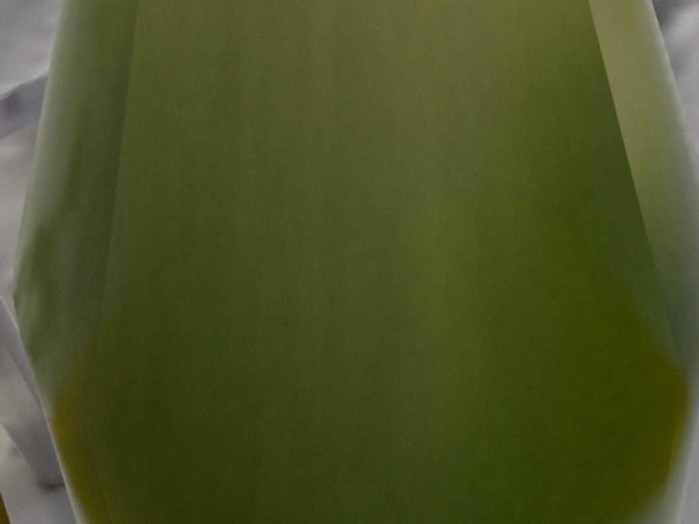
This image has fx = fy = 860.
Input: Looking at the image, is the surface at (7, 24) situated on the gripper's left or right?
Output: left
Input: Along the approach direction, how far must the gripper still advance to reach the surface at (7, 24) (inches)?
Output: approximately 12.2 in
